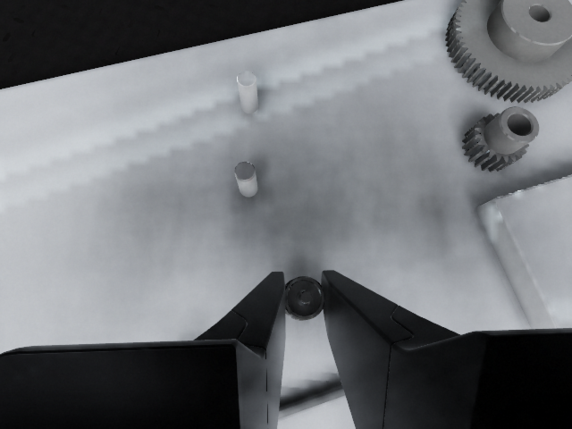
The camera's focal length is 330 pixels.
What advance is still needed to bring the fingertips level with the small grey gear located at column 493, row 135 in meters? No need to be exact. 0.03 metres
The small grey gear located at column 493, row 135 - right of the hand or not? (yes/no) yes
Need the vertical delta between the gripper's pointing axis and the small grey gear located at column 493, row 135 in gripper coordinates. (Unit: meters) No need to be exact. 0.05 metres up
